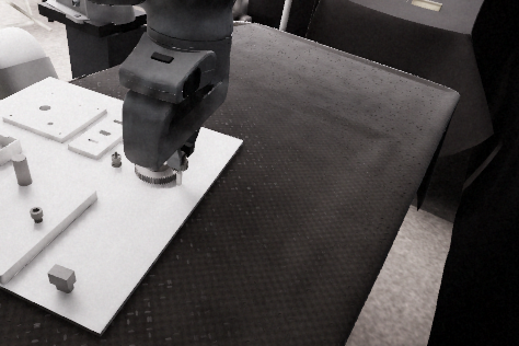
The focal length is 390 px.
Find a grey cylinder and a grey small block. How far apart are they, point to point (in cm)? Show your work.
Grey cylinder: pixel (22, 161), depth ≈ 45.5 cm
Grey small block: pixel (57, 278), depth ≈ 37.2 cm
Difference in the image plane ≈ 14.0 cm
Depth difference = 45.5 − 37.2 = 8.3 cm
Distance = √(difference in the image plane² + depth difference²) = √(14.0² + 8.3²) = 16.3 cm
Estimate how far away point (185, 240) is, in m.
0.470
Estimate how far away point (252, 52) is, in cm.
96.4
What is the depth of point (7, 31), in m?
0.821
